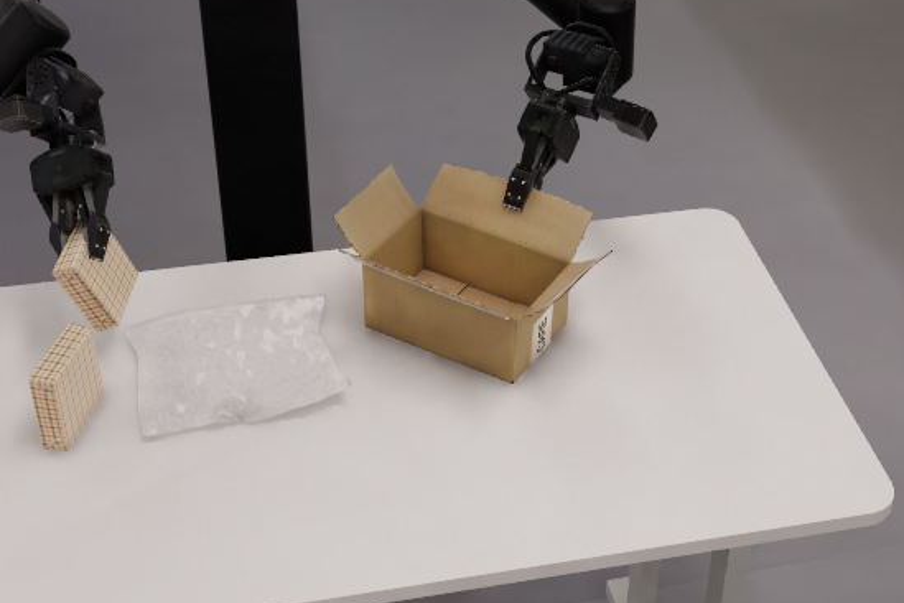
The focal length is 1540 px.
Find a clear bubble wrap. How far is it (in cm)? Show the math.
Location: (181, 389)
Opposite edges: (136, 378), (329, 349)
Apparent span = sqrt((329 - 136)^2 + (378 - 349)^2) = 195 px
Actual span ≈ 23.1 cm
Depth = focal length * actual span / apparent span = 1540 * 23.1 / 195 = 182.4 cm
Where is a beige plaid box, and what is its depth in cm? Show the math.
Location: (71, 359)
Opposite edges: (57, 339), (76, 437)
Apparent span = sqrt((76 - 57)^2 + (437 - 339)^2) = 100 px
Actual span ≈ 11.7 cm
Depth = focal length * actual span / apparent span = 1540 * 11.7 / 100 = 180.2 cm
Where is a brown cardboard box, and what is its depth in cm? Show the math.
Location: (443, 299)
Opposite edges: (336, 212), (567, 303)
Apparent span = sqrt((567 - 336)^2 + (303 - 212)^2) = 248 px
Actual span ≈ 30.5 cm
Depth = focal length * actual span / apparent span = 1540 * 30.5 / 248 = 189.4 cm
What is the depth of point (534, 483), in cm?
172.1
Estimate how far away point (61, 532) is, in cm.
164.2
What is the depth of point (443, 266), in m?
2.002
